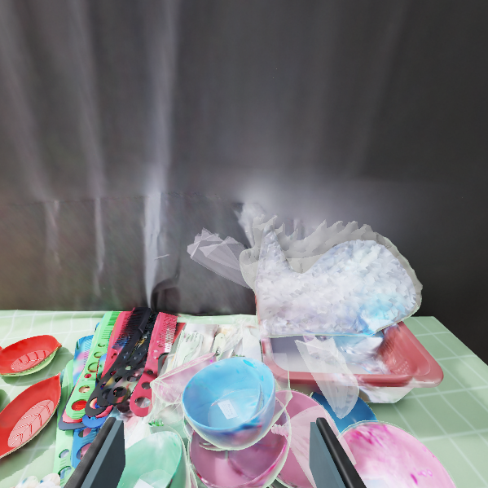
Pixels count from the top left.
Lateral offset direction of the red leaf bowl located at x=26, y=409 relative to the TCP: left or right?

Left.

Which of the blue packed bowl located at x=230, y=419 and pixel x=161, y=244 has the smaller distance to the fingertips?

The blue packed bowl located at x=230, y=419.

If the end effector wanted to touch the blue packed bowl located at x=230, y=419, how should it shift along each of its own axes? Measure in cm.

0.9 cm right, then 5.1 cm down, then 6.6 cm forward.

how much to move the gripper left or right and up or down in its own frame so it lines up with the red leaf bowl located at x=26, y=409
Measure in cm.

28.5 cm left, then 18.5 cm down.

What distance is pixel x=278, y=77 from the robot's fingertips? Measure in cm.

37.4 cm.

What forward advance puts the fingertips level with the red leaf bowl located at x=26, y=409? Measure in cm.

22.6 cm.

